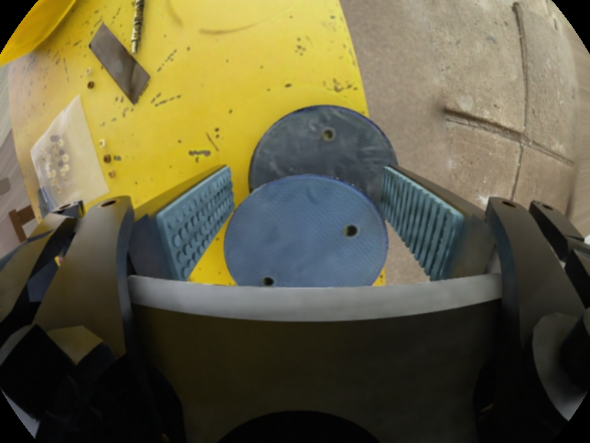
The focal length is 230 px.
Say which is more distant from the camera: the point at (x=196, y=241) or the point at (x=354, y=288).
The point at (x=196, y=241) is more distant.

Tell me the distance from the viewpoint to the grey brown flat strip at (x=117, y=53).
Depth: 0.094 m.

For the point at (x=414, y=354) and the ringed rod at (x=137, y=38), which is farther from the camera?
The ringed rod at (x=137, y=38) is farther.

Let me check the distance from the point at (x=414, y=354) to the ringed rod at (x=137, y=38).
It comes to 0.180 m.

